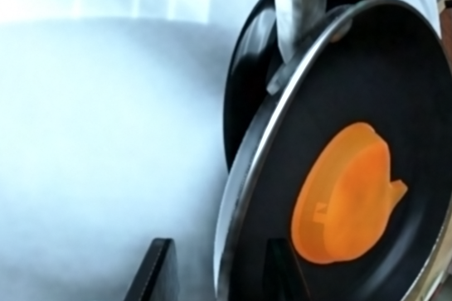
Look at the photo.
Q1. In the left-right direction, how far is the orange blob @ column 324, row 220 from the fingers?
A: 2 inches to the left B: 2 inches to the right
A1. B

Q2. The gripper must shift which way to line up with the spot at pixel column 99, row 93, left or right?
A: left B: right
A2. A

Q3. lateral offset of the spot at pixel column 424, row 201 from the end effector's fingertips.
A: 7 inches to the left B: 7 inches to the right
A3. B

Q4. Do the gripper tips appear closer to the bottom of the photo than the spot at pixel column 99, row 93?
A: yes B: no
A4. A

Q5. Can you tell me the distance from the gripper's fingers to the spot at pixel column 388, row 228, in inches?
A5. 6 inches.

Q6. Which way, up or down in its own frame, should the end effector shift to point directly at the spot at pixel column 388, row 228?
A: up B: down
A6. B

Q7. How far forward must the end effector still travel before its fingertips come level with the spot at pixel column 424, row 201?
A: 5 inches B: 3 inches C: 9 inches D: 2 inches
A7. B

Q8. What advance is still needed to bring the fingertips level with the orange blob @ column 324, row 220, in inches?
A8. 1 inch.

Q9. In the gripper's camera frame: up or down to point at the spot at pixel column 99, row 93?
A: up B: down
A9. A

